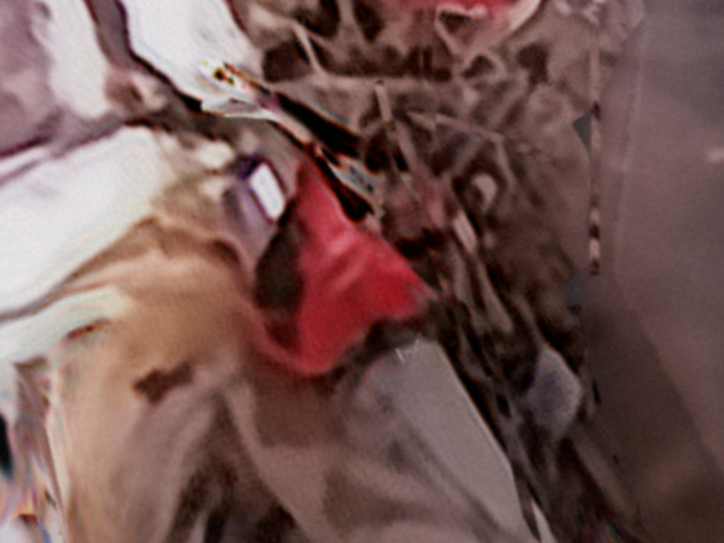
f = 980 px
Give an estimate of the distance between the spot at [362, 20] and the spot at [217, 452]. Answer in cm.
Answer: about 21.0 cm
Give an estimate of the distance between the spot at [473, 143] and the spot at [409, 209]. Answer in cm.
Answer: about 5.4 cm
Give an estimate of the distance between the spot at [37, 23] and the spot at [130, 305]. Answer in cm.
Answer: about 14.9 cm
